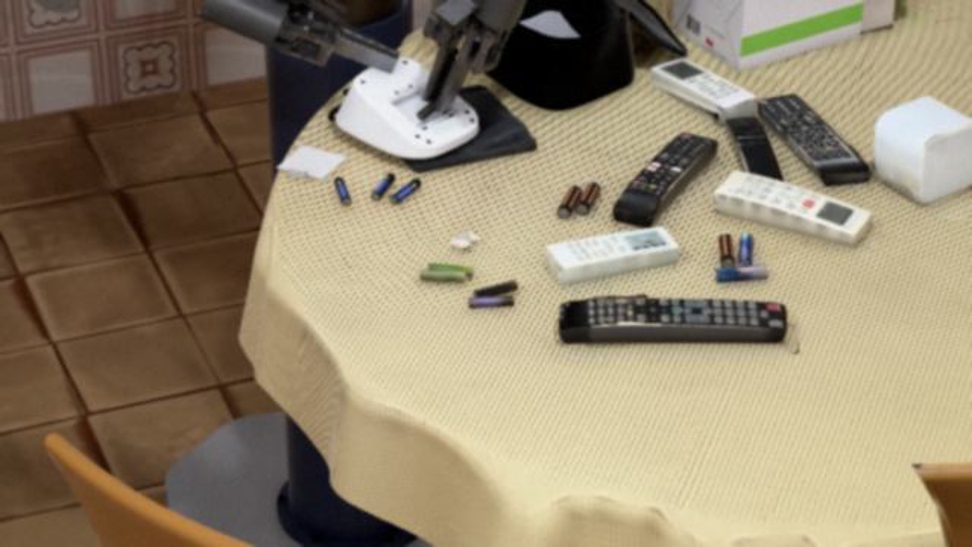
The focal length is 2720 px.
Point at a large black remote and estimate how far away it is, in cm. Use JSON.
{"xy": [597, 328], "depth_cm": 249.1}
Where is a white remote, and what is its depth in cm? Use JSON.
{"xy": [579, 254], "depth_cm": 260.0}
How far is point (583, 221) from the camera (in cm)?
269.7
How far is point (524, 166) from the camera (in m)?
2.792
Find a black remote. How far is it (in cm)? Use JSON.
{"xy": [826, 155], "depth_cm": 276.3}
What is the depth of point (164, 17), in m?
4.609
